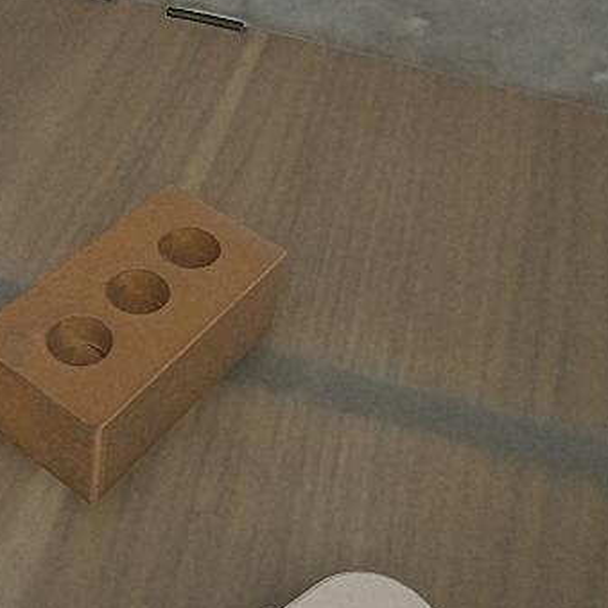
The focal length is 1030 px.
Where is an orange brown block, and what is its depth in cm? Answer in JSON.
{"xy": [63, 382], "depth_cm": 30.9}
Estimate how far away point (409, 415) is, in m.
0.361
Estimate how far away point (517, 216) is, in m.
0.449
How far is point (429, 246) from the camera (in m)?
0.429
